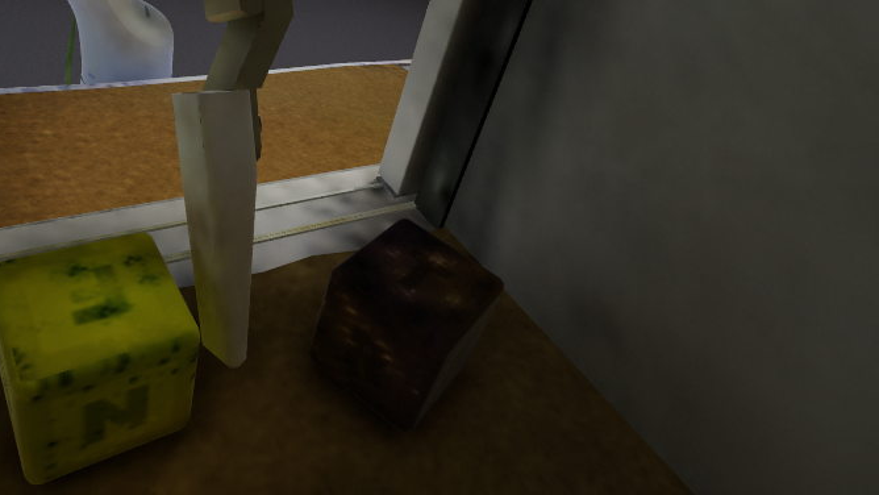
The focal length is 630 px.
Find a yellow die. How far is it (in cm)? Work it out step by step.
Pixel: (87, 323)
Edge pixels: (74, 246), (122, 451)
Size in pixels = sqrt((122 - 74)^2 + (451 - 246)^2) = 211 px
Actual size: about 4.8 cm
Depth = focal length * actual size / size in pixels = 630 * 4.8 / 211 = 14.3 cm
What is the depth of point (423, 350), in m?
0.152
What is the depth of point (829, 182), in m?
0.138
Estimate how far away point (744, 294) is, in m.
0.157
